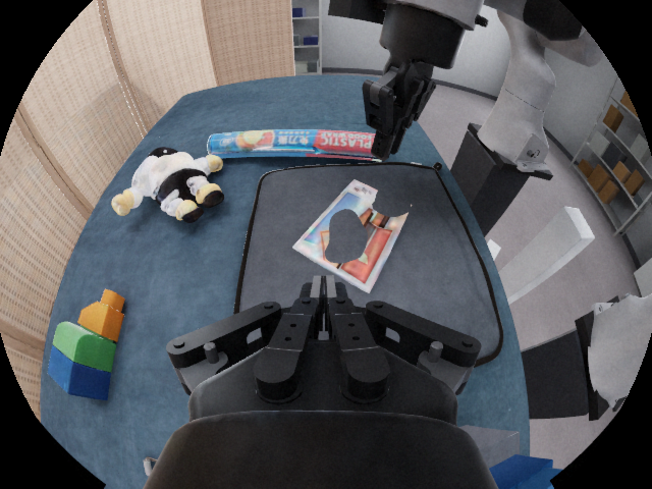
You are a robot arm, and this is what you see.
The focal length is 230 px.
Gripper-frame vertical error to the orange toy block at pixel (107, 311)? Down by 4.9 cm.
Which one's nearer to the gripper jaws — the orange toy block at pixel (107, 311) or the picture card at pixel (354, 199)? The picture card.
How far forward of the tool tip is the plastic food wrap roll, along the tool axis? 21.3 cm.
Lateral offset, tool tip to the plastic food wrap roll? Left by 5.1 cm.
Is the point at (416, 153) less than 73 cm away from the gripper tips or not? Yep.
